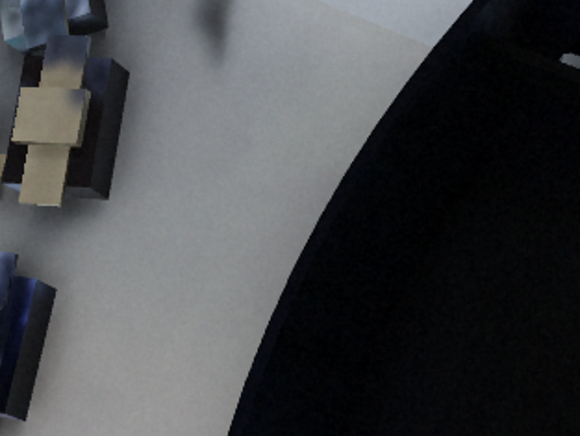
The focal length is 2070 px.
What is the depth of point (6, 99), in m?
0.417
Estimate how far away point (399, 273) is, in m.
0.366
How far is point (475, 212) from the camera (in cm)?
37.0
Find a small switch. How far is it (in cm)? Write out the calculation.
Pixel: (50, 164)
Opposite edges: (52, 205), (82, 35)
Size in the image = sqrt((82 - 52)^2 + (205 - 35)^2) = 173 px
True size: about 3.4 cm
Depth = focal length * true size / size in the image = 2070 * 3.4 / 173 = 40.7 cm
